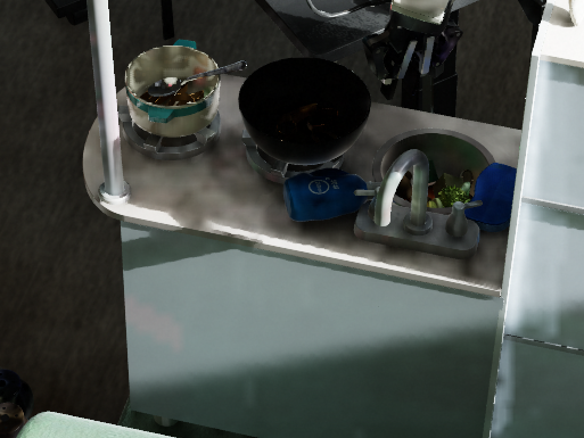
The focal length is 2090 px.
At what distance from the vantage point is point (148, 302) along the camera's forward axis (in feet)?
9.073

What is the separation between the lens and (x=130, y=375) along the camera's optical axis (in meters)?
2.881

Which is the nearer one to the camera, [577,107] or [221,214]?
[577,107]

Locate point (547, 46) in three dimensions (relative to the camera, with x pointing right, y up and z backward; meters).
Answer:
(0.285, 0.193, -2.327)

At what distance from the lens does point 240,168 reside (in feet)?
8.947

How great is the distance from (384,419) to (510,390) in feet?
0.622

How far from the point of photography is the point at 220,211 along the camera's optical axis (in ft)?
8.760

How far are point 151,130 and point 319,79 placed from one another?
23.2 centimetres

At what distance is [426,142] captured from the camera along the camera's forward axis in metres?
2.790

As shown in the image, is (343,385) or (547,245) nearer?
(547,245)

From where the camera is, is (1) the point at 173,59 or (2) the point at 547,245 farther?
(1) the point at 173,59

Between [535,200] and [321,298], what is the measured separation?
346mm

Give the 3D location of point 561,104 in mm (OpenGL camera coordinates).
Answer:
(306, 130, -2361)

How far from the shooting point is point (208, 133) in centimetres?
273.5

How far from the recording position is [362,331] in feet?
8.844

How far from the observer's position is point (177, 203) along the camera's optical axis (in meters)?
2.679

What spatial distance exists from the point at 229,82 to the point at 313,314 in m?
0.363
